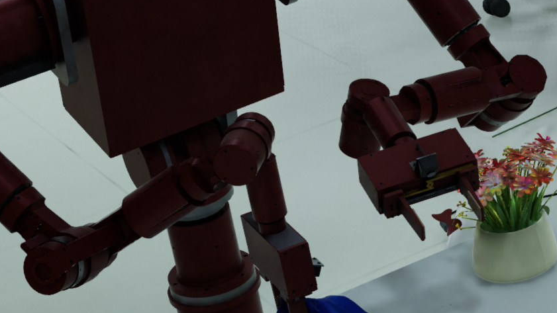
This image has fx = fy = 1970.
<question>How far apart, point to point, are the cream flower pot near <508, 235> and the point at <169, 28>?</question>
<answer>0.55 meters</answer>
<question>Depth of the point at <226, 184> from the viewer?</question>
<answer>2.95 meters</answer>
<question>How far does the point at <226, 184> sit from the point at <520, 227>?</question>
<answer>0.47 meters</answer>
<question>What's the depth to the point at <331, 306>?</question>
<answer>2.69 meters</answer>
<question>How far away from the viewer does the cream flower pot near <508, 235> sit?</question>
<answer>2.72 meters</answer>
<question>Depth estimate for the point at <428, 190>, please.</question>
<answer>2.58 meters</answer>
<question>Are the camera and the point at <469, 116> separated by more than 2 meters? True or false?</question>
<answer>True</answer>
